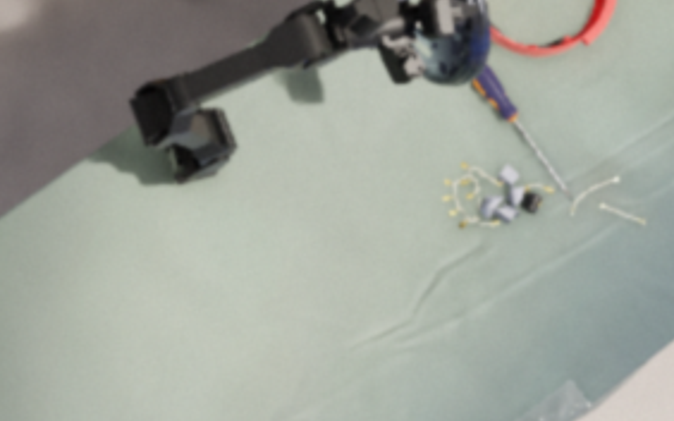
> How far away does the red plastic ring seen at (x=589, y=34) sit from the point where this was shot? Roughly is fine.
4.5m
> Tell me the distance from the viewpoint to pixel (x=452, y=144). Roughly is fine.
4.5m
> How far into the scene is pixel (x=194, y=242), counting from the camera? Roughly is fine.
4.4m
